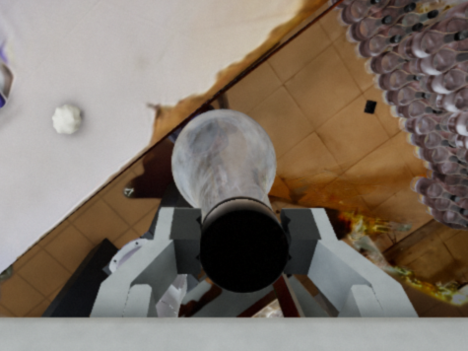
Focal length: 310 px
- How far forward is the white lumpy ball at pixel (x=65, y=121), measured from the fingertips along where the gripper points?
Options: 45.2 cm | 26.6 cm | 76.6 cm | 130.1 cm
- 26.6 cm
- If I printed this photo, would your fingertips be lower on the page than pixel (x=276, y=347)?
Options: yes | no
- no
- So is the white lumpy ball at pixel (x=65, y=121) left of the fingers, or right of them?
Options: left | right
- left
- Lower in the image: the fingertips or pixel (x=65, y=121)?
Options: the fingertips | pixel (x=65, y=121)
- the fingertips
